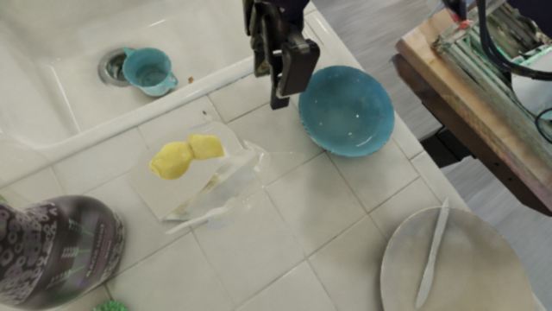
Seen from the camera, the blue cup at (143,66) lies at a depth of 597 mm.
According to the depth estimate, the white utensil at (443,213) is 374 mm from the camera.
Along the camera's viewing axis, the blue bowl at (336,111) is 428 mm out.
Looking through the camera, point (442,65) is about 657 mm away.
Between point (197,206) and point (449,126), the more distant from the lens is point (449,126).
